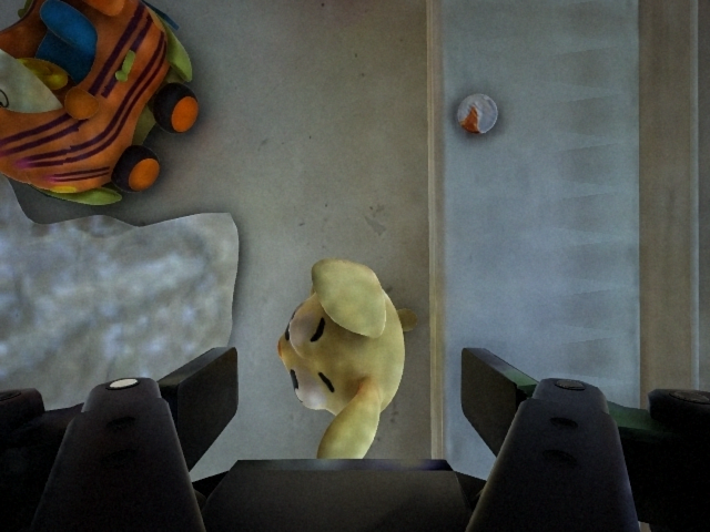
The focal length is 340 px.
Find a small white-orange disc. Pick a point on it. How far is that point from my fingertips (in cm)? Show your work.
Where the fingertips would meet: at (350, 370), depth ≈ 12.0 cm
Small white-orange disc: at (482, 110), depth ≈ 13.7 cm
Forward = object depth - fingertip depth = 13.7 - 12.0 = 1.7 cm
Right of the fingertips ≈ 5.3 cm
Down from the fingertips ≈ -10.0 cm
Straight-line distance = √(forward² + right² + down²) = √(1.7² + 5.3² + (-10.0)²) = 11.4 cm
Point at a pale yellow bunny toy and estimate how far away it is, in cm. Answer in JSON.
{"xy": [343, 333], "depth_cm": 11.7}
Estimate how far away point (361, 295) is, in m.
0.093
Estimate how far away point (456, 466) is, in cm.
14.3
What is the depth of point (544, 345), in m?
0.143
